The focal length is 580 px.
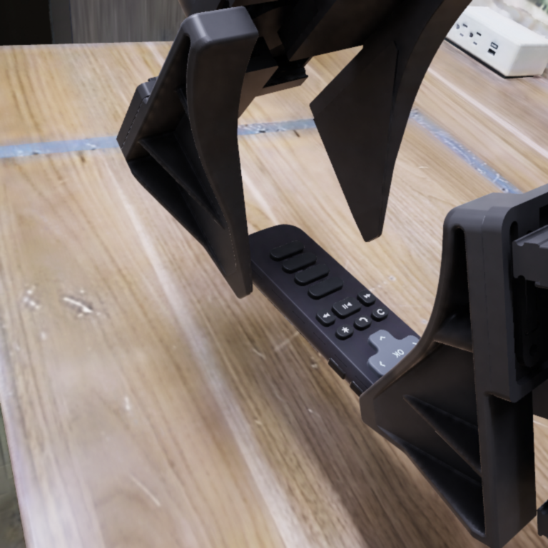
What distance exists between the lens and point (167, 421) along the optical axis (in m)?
0.32

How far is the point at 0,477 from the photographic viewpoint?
1.16 metres

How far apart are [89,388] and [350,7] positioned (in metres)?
0.24

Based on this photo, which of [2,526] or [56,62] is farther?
[2,526]

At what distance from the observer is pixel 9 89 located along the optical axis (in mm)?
562

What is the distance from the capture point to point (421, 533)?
294 mm

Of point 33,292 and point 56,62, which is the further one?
point 56,62

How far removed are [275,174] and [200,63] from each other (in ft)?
1.15

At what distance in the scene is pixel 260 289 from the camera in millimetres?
278

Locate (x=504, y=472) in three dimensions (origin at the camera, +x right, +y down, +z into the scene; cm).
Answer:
(6.4, 5.5, 16.2)

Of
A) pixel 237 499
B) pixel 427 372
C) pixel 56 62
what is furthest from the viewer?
pixel 56 62

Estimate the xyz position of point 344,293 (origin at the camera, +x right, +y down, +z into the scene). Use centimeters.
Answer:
(3.3, 0.9, 27.0)

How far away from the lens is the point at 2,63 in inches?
23.59

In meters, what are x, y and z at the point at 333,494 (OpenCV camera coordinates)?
(0.031, 0.114, 0.302)

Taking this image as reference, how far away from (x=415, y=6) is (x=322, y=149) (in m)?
0.34

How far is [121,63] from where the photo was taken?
0.64 m

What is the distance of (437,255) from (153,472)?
0.930ft

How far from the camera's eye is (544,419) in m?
0.36

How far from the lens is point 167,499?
28.7 centimetres

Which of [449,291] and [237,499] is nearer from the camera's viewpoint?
[449,291]

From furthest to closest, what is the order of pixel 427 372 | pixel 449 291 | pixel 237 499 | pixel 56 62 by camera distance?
pixel 56 62
pixel 237 499
pixel 427 372
pixel 449 291

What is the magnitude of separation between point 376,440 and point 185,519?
11.5cm

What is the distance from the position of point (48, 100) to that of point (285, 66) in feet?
1.19
